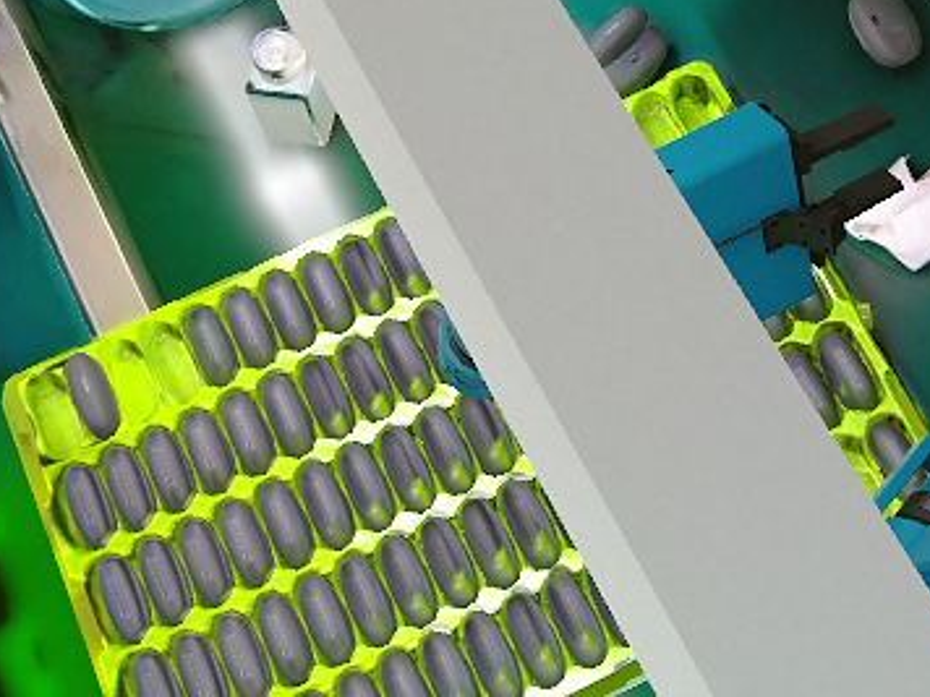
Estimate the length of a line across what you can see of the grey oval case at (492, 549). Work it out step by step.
True size ≈ 6.7 cm
Endpoints: (467, 500), (511, 586)
Size in pixels = √((511 − 467)² + (586 − 500)²) = 97 px
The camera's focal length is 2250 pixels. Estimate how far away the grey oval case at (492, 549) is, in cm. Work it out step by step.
Distance = focal length × true size / size in pixels = 2250 × 6.7 / 97 = 155.4 cm
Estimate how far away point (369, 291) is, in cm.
164.6
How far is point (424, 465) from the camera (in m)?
1.584
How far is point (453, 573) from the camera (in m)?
1.537
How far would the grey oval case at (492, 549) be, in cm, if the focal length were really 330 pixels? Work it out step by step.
Distance = focal length × true size / size in pixels = 330 × 6.7 / 97 = 22.8 cm
